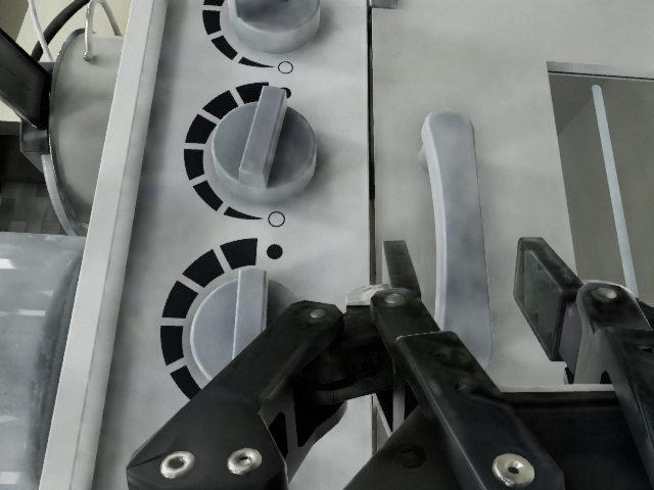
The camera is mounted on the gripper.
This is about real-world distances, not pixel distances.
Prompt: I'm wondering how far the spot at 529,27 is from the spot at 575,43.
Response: 23mm.

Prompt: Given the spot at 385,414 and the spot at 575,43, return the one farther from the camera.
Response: The spot at 575,43.

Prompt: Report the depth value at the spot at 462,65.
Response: 236mm.

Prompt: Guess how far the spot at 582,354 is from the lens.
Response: 114mm.

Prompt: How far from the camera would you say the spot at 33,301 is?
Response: 177mm.

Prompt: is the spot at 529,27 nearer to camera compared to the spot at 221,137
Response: No.

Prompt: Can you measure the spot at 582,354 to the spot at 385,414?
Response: 45mm.

